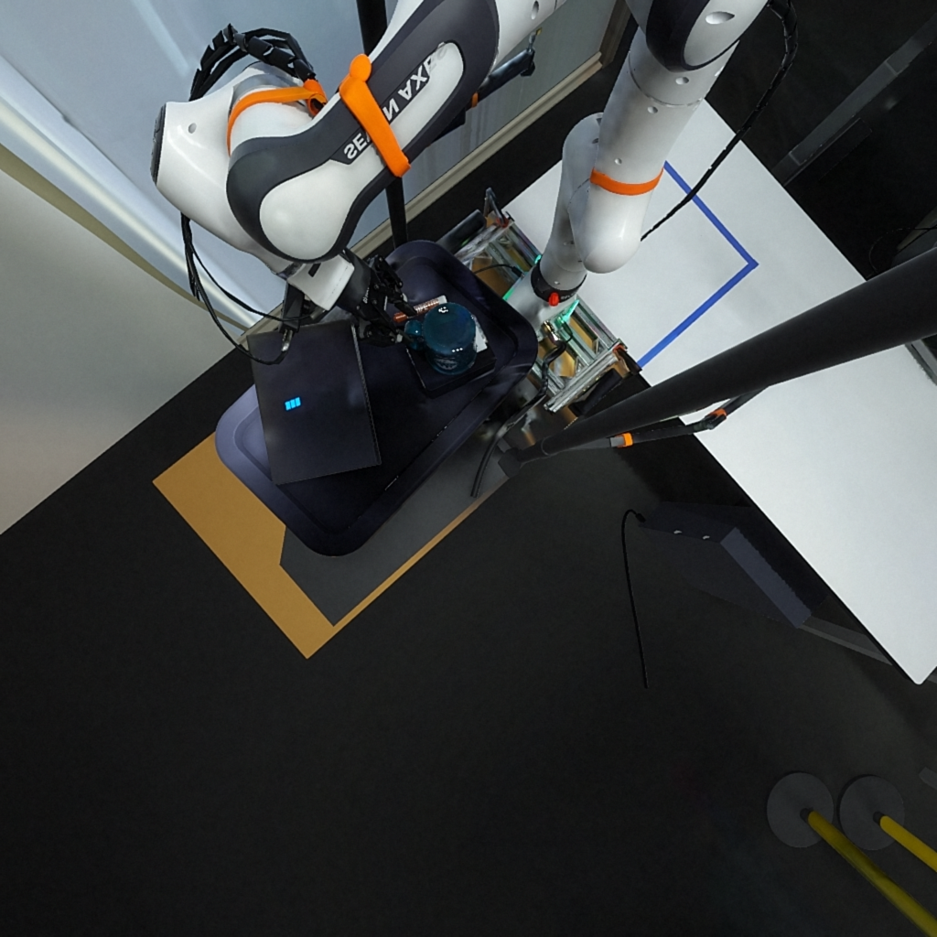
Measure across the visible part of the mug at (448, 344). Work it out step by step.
True size ~ 13.1 cm
Edge pixels: (429, 310), (464, 372)
Size in the image = sqrt((464 - 429)**2 + (372 - 310)**2) = 71 px
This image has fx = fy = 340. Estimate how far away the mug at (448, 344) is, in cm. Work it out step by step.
Depth = focal length * true size / size in the image = 340 * 13.1 / 71 = 62.7 cm
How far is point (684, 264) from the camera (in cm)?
103.9
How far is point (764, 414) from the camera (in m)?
1.029
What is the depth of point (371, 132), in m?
0.264
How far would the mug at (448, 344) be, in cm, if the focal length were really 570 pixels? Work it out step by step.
Depth = focal length * true size / size in the image = 570 * 13.1 / 71 = 105.2 cm
